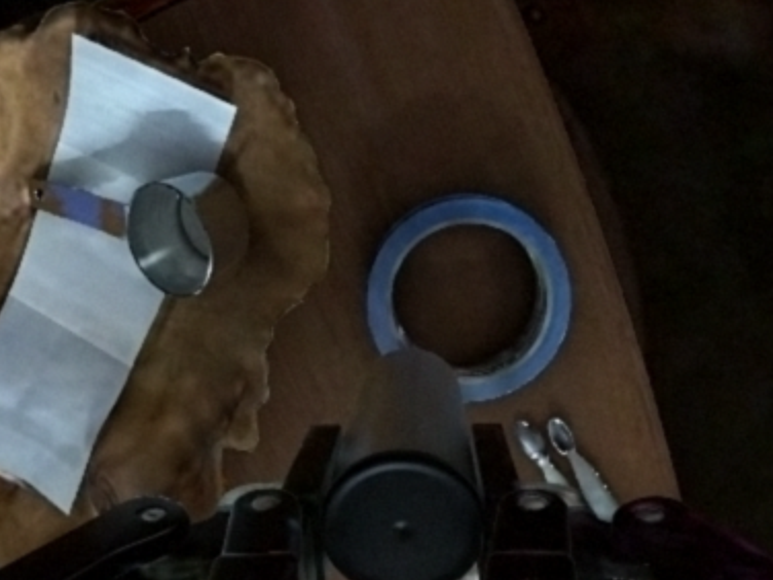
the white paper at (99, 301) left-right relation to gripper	left
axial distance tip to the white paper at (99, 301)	0.162 m
